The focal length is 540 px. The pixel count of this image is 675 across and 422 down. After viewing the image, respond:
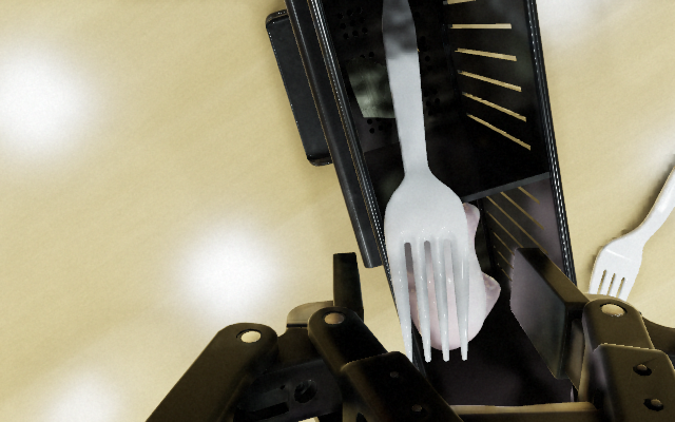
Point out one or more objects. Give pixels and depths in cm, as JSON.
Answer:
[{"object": "white fork", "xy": [417, 213], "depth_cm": 16.8}]

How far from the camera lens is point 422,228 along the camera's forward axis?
0.166 metres

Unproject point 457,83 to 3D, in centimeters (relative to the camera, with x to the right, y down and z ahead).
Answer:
(5.5, -5.9, 25.0)

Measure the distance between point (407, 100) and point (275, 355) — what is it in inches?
4.67

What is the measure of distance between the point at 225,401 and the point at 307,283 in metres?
0.206

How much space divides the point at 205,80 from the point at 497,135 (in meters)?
0.142

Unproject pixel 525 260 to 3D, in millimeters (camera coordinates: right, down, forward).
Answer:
(54, 14, 156)

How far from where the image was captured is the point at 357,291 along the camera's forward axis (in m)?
0.139

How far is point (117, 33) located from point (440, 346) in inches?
8.06

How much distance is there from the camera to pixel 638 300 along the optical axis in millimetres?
312

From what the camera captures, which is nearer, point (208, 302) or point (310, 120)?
point (310, 120)

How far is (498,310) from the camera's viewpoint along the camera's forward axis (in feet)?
0.876

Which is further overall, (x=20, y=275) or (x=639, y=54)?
(x=20, y=275)

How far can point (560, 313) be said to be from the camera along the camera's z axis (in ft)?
0.440

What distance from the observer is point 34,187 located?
28.0cm

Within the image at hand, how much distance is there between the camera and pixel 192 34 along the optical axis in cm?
25.7

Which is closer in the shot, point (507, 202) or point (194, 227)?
point (507, 202)

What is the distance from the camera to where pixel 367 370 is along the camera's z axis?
96 millimetres
